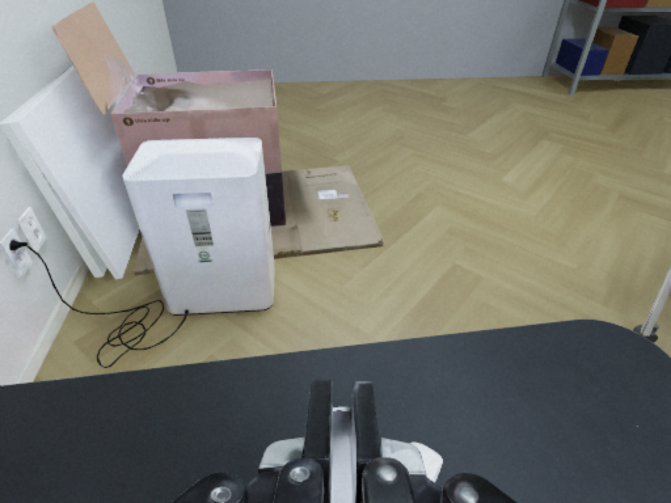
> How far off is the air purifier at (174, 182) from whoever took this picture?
The depth is 3.6 ft.
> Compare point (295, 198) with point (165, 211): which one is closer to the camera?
Point (165, 211) sits closer.
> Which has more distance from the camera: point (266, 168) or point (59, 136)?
I think point (266, 168).
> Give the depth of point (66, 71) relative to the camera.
4.9 ft from the camera.
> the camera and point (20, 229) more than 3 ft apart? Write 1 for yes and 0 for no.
1
